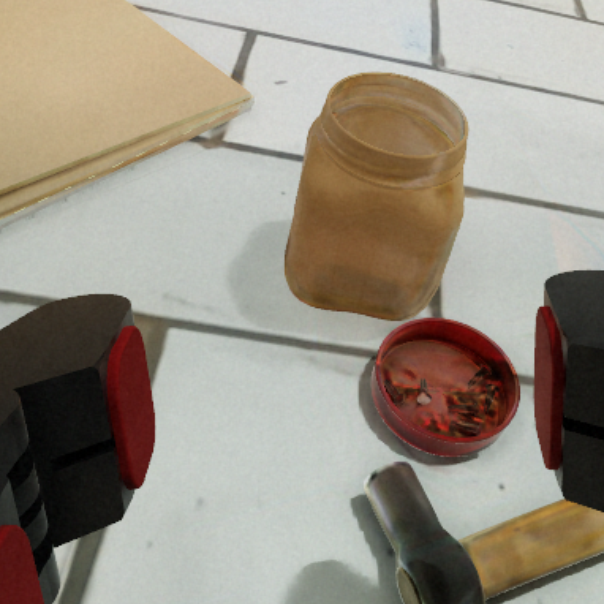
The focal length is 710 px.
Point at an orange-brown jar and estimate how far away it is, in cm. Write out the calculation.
Pixel: (359, 234)
Opposite edges: (358, 314), (404, 76)
Size in pixels = sqrt((404 - 358)^2 + (314 - 76)^2) = 242 px
True size: about 10.9 cm
Distance from the camera = focal length * true size / size in pixels = 710 * 10.9 / 242 = 32.0 cm
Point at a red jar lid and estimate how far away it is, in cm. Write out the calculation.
Pixel: (429, 353)
Opposite edges: (377, 354), (510, 420)
Size in pixels = sqrt((510 - 377)^2 + (420 - 354)^2) = 148 px
True size: about 6.3 cm
Distance from the camera = focal length * true size / size in pixels = 710 * 6.3 / 148 = 30.2 cm
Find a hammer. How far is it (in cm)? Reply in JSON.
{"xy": [457, 571], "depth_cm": 23.9}
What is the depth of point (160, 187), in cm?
37.3
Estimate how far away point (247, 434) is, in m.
0.28
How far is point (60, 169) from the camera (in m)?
0.35
